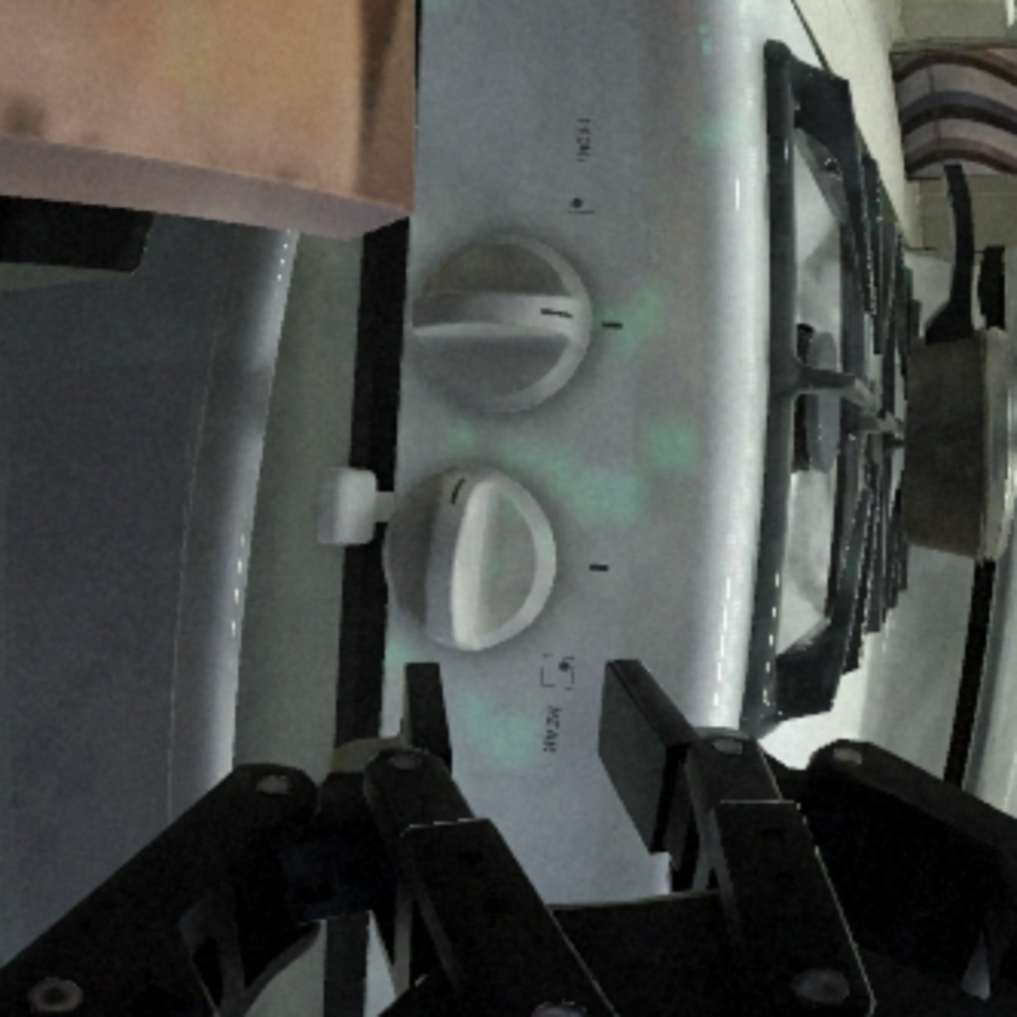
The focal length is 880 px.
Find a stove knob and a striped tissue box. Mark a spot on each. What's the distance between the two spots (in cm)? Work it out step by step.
Stove knob: pixel (456, 523), depth: about 24.8 cm
Striped tissue box: pixel (981, 93), depth: about 55.1 cm
Difference across the image: about 57.6 cm
Depth difference = 55.1 - 24.8 = 30.3 cm
Total distance = sqrt(difference across the image^2 + depth difference^2) = sqrt(57.6^2 + 30.3^2) = 65.1 cm
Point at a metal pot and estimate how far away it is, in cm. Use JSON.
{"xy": [951, 462], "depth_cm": 45.7}
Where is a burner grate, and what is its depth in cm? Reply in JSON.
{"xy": [813, 105], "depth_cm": 27.8}
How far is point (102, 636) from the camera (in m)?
0.399
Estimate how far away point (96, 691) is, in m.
0.404
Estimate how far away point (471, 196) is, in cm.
27.3
